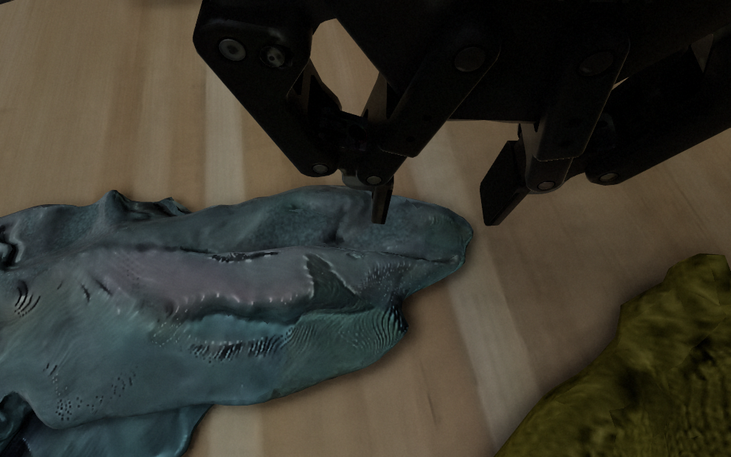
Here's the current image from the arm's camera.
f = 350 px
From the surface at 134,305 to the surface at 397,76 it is 18.6 cm.
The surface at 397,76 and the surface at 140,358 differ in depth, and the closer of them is the surface at 397,76.
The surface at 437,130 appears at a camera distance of 8.9 cm.
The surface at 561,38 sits 7.2 cm from the camera.
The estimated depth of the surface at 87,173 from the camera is 25.4 cm.
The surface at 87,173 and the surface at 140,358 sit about 15.5 cm from each other.
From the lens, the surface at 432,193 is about 20.5 cm away.
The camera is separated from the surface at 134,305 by 19.0 cm.
